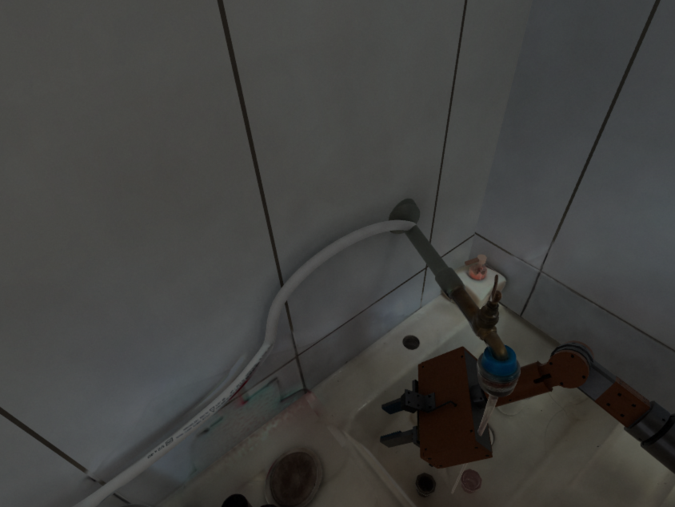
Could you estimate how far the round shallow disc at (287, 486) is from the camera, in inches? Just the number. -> 23.8
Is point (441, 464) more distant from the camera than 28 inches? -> no
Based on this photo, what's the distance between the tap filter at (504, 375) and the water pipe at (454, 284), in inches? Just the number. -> 4.8
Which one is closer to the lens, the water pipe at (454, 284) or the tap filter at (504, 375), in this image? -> tap filter
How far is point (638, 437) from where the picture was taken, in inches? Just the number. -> 18.5
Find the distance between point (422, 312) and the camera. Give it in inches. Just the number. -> 33.3
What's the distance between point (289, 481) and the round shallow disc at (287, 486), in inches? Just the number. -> 0.3
